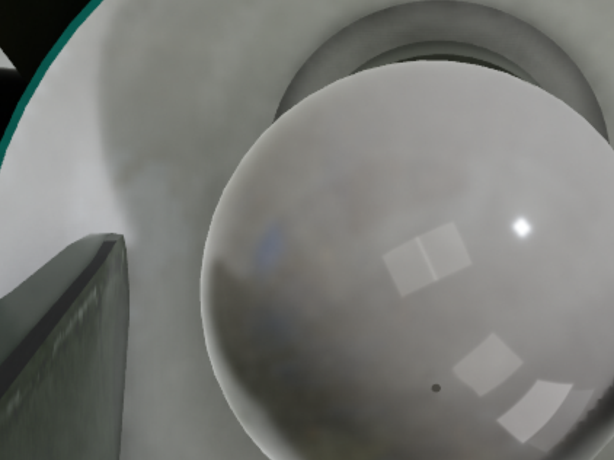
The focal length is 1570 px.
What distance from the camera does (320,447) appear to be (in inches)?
7.00

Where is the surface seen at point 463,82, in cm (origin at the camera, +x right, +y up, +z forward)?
(1.8, 1.7, 18.2)

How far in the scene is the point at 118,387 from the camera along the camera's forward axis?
0.650 ft

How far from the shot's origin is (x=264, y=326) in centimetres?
17.6

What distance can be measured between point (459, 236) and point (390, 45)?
8.0 centimetres

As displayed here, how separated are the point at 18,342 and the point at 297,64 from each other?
91mm

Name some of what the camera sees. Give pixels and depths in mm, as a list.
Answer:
- white light bulb [354, 316]: 170 mm

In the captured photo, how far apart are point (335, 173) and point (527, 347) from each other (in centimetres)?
2.8

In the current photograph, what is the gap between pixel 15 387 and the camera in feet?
0.507

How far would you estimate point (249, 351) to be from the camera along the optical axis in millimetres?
179

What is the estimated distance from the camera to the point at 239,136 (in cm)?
24.2

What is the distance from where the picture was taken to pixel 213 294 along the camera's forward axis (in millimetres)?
186

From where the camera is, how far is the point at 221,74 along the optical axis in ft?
0.748

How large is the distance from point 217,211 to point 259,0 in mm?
41

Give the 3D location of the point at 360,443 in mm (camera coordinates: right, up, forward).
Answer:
(6, -23, 175)

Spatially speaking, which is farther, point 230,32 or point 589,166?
point 230,32
